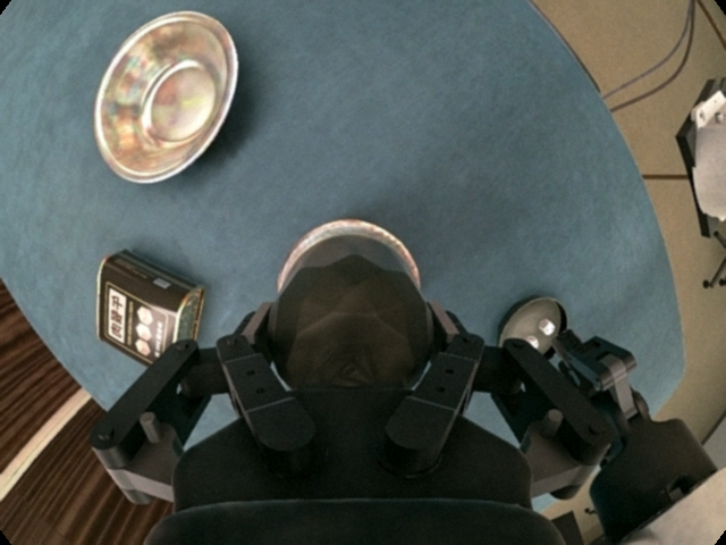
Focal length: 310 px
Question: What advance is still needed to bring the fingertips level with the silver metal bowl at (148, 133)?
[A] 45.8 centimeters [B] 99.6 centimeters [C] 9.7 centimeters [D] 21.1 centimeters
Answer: C

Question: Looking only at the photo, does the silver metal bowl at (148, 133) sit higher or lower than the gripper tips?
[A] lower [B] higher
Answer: B

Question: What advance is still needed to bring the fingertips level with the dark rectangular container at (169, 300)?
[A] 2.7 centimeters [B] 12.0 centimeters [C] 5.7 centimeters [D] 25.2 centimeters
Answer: C

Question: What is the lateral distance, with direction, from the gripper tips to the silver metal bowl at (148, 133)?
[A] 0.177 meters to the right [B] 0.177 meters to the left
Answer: B

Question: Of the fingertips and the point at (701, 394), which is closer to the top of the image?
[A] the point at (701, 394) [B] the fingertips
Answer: B

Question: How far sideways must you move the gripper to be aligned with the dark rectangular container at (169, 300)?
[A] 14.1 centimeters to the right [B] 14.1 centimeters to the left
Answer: B

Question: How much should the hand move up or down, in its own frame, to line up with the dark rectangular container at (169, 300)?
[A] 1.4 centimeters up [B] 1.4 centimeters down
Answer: B

